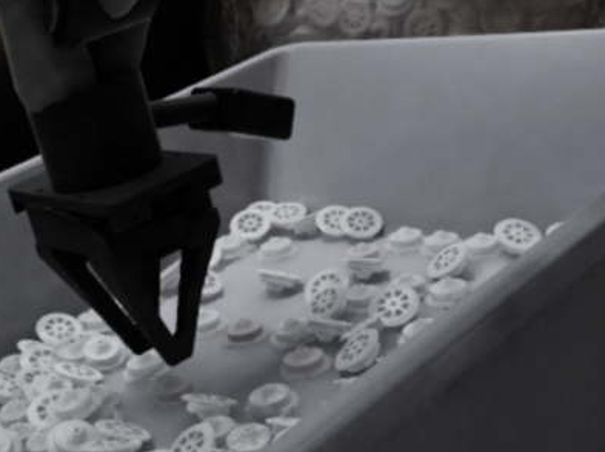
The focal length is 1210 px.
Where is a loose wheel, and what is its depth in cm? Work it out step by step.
Position in the image: (268, 402)
Endpoints: (248, 402), (298, 402)
Apparent span = 298 - 248 = 50 px
Actual span ≈ 2.5 cm
Depth = focal length * actual span / apparent span = 1210 * 2.5 / 50 = 60.5 cm
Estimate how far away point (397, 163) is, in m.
0.795
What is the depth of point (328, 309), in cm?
67.4
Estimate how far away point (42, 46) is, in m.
0.529
